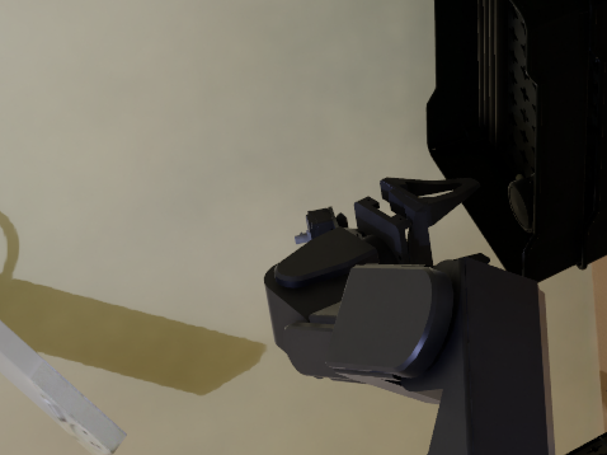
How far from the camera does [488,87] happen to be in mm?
2698

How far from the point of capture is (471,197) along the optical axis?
2.731 metres

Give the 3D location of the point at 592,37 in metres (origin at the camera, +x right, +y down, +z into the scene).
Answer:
(0.226, -0.149, 2.458)

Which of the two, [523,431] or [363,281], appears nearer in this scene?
[523,431]

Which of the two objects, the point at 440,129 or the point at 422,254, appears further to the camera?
the point at 440,129

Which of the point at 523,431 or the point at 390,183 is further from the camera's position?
the point at 390,183

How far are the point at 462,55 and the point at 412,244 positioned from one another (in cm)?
21.1

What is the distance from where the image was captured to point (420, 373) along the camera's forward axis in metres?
2.249

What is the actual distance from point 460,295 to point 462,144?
545mm

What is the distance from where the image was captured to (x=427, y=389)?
7.356ft

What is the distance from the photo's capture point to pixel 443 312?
7.323 feet

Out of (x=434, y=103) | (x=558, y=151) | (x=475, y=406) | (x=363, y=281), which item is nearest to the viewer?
(x=475, y=406)

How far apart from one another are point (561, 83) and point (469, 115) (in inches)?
10.81

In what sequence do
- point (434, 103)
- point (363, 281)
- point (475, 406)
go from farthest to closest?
1. point (434, 103)
2. point (363, 281)
3. point (475, 406)

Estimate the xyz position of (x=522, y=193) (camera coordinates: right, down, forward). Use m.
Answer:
(0.184, -0.028, 2.634)

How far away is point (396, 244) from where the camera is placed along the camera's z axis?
2.568 m

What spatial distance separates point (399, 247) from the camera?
2566mm

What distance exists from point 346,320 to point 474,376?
0.621ft

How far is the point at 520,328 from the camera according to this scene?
7.368ft

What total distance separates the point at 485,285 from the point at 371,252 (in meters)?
0.310

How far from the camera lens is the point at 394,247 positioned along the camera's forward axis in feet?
8.444

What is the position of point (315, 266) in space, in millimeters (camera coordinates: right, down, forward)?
(10, 31, 2546)

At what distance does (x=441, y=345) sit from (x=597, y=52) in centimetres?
35.3
